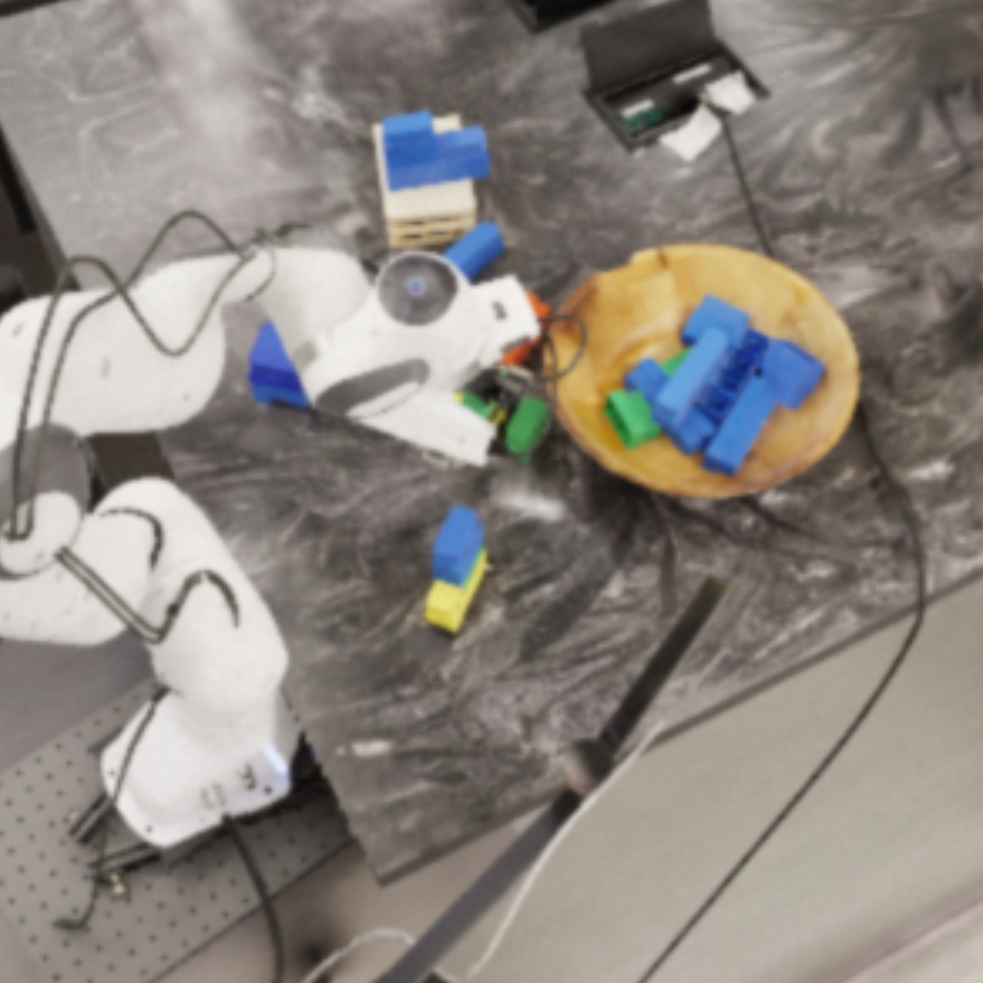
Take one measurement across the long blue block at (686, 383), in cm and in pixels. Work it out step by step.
True size ≈ 13.5 cm
Edge pixels: (657, 424), (724, 333)
Size in pixels = √((724 - 657)² + (424 - 333)²) = 113 px
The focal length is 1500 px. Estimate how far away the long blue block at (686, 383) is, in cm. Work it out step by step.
Distance from the camera = focal length × true size / size in pixels = 1500 × 13.5 / 113 = 179.2 cm
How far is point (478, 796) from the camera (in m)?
1.515
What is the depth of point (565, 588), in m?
1.637
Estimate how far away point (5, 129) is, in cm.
201.3
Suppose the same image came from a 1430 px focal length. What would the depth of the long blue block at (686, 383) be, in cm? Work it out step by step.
Distance from the camera = focal length × true size / size in pixels = 1430 × 13.5 / 113 = 170.8 cm
